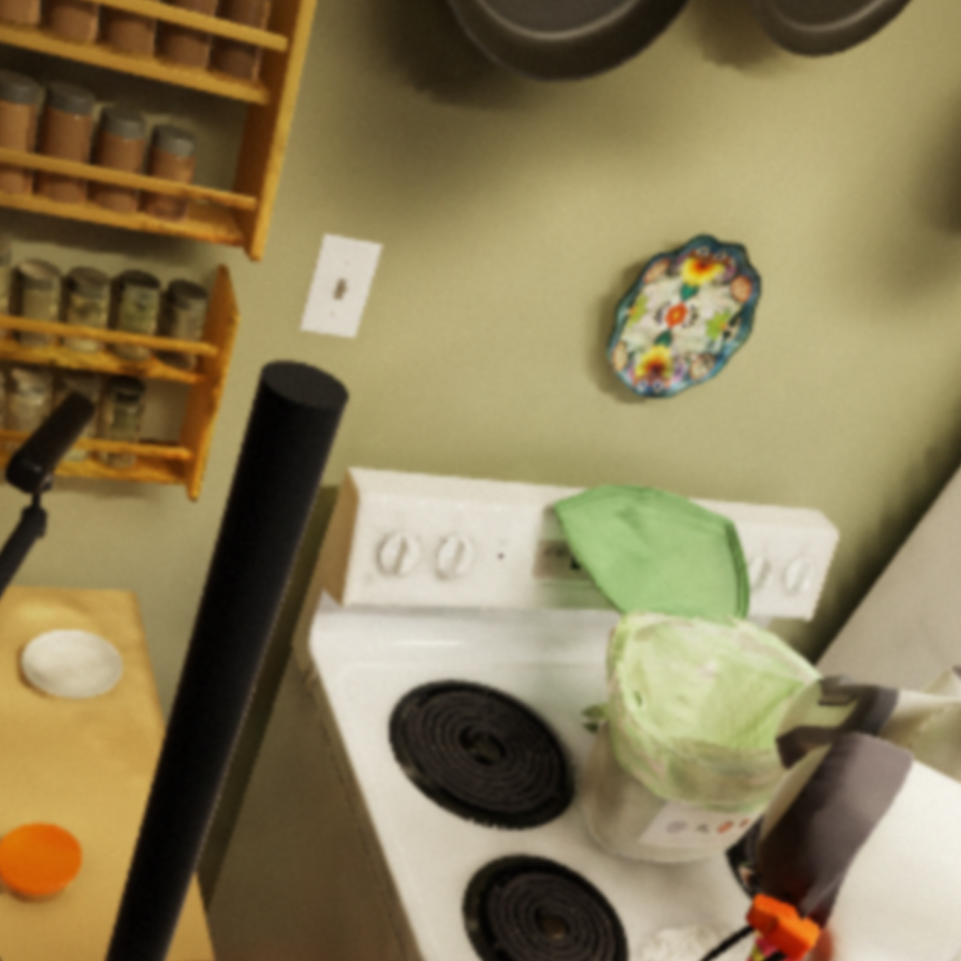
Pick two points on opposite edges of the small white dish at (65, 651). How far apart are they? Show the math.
Real span ~ 10.6 cm
Edges: (23, 663), (121, 663)
Span in pixels = 121 - 23 = 98 px
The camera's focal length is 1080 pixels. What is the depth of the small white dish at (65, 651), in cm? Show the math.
Distance from the camera = focal length * real span / span in pixels = 1080 * 10.6 / 98 = 116.8 cm
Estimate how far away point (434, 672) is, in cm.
142.9
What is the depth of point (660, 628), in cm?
126.1
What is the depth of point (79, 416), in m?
0.994
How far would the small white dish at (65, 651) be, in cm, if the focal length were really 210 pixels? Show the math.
Distance from the camera = focal length * real span / span in pixels = 210 * 10.6 / 98 = 22.7 cm
